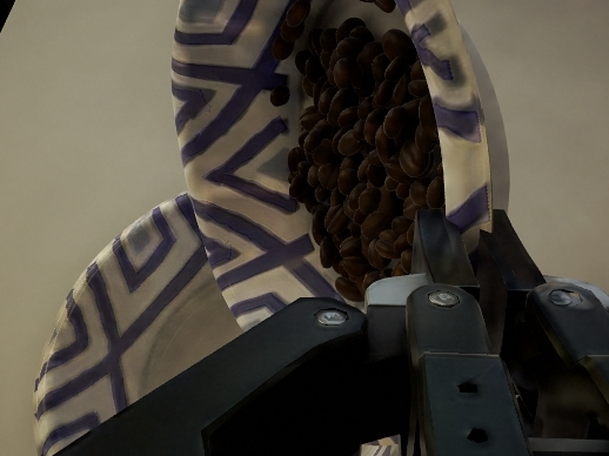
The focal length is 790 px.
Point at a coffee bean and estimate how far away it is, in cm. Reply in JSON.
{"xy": [402, 169], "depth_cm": 21.5}
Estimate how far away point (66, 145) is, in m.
0.381
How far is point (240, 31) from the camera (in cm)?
24.4
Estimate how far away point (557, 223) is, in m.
0.299
